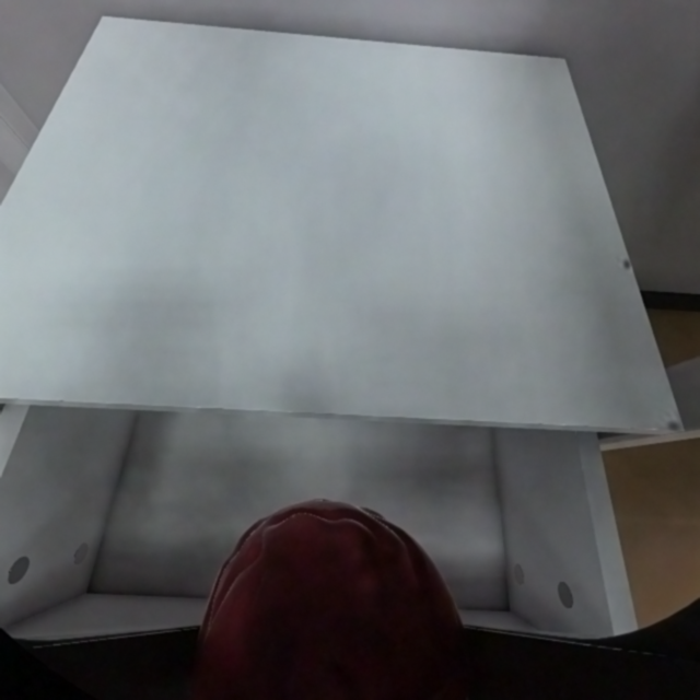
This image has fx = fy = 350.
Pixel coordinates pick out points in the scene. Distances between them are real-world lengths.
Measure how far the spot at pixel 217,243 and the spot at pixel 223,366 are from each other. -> About 86 mm
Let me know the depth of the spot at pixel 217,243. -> About 225 mm
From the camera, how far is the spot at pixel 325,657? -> About 70 mm
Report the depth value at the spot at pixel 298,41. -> About 312 mm
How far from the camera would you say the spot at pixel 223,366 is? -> About 195 mm
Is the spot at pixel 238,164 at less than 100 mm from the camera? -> No
